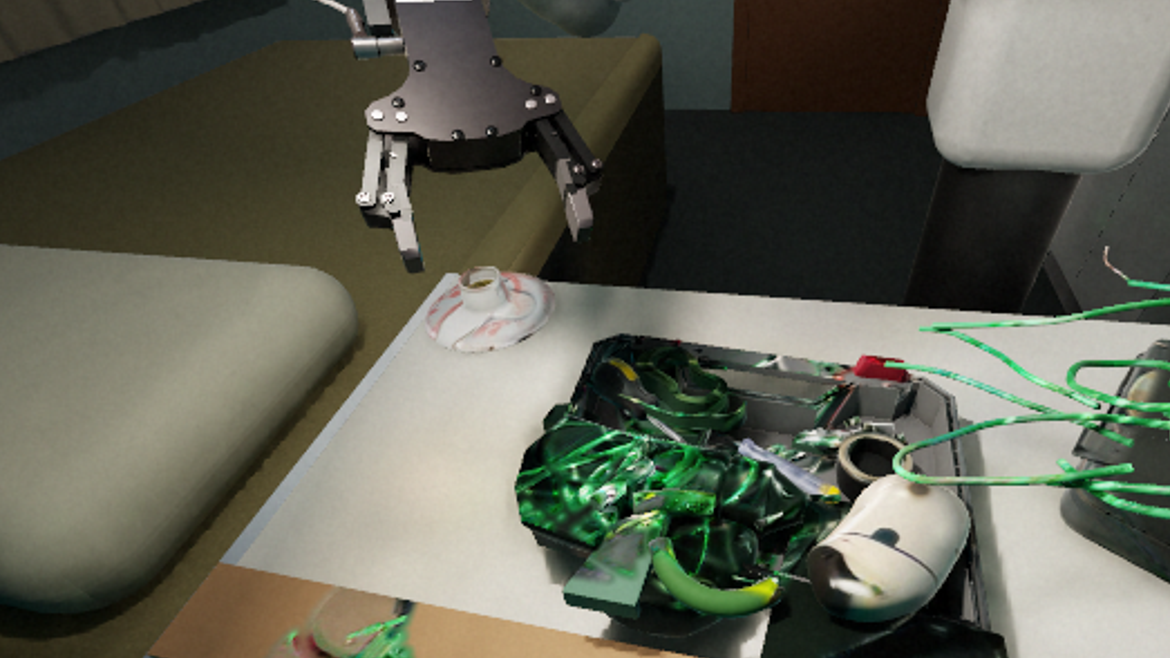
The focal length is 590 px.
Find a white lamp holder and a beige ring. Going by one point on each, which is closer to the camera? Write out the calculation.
White lamp holder: at (493, 307), depth ~ 60.7 cm
Beige ring: at (891, 444), depth ~ 42.9 cm
Depths: 42.9 < 60.7
Closer: beige ring
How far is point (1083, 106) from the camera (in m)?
0.499
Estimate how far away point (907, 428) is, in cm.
47.7
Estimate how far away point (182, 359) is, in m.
0.574
